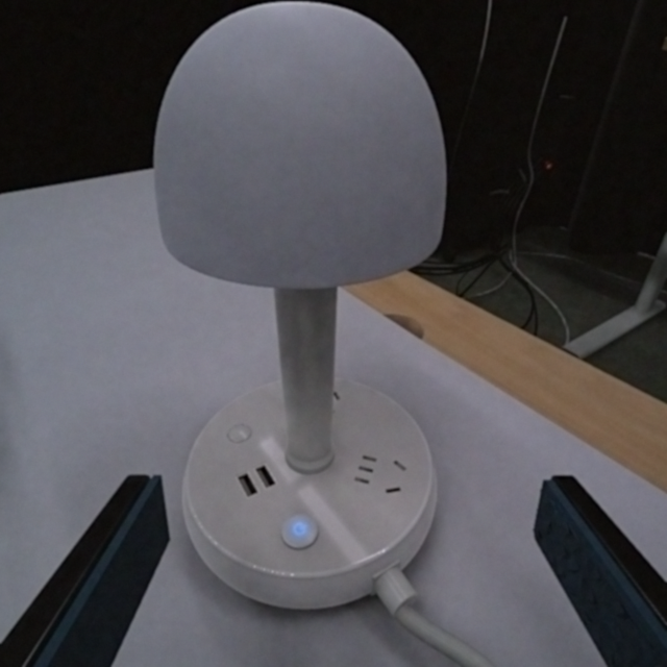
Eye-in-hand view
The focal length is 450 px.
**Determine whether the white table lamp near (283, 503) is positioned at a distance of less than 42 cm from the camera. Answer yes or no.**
Yes.

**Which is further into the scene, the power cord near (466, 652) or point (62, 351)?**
Farther: point (62, 351)

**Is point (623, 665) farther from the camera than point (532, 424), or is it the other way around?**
Point (532, 424) is deeper.

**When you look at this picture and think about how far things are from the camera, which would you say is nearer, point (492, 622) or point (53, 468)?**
Looks like point (492, 622).

